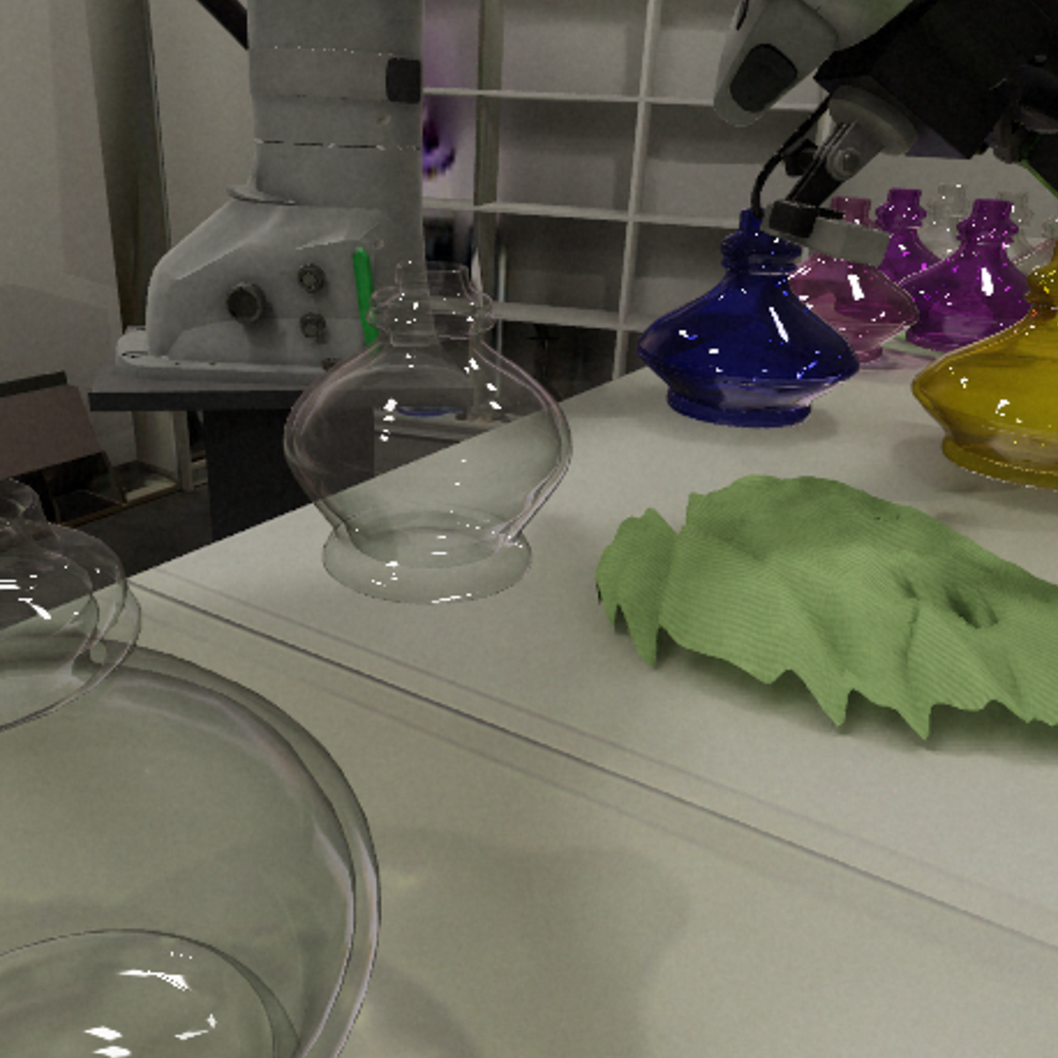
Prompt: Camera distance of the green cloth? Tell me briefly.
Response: The range from the camera to the green cloth is 33.3 cm.

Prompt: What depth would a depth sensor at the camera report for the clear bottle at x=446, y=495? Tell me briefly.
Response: Along the camera's viewing axis, the clear bottle at x=446, y=495 is 34.8 cm out.

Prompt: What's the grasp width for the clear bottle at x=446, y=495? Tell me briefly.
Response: The width across the clear bottle at x=446, y=495 works out to 9.9 cm.

